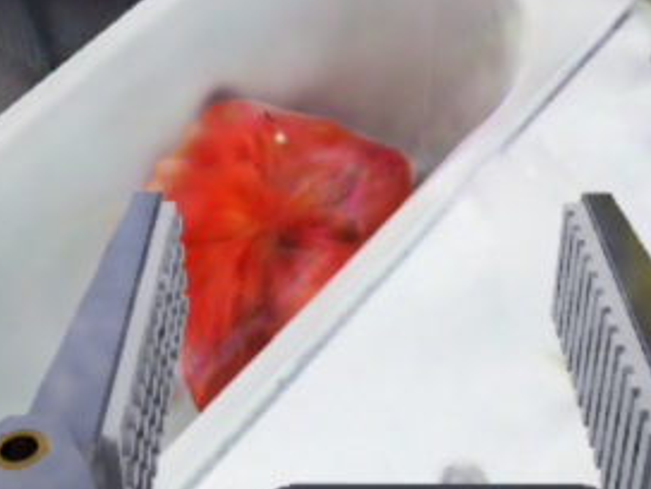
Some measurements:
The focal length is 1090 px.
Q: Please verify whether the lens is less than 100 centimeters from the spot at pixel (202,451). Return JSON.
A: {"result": true}
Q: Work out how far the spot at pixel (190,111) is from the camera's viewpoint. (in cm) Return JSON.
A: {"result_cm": 91.1}
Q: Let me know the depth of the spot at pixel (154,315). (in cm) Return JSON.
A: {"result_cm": 15.0}
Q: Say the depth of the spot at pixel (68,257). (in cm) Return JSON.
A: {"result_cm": 87.0}
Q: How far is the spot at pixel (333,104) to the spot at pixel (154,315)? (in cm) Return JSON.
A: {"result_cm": 85.1}
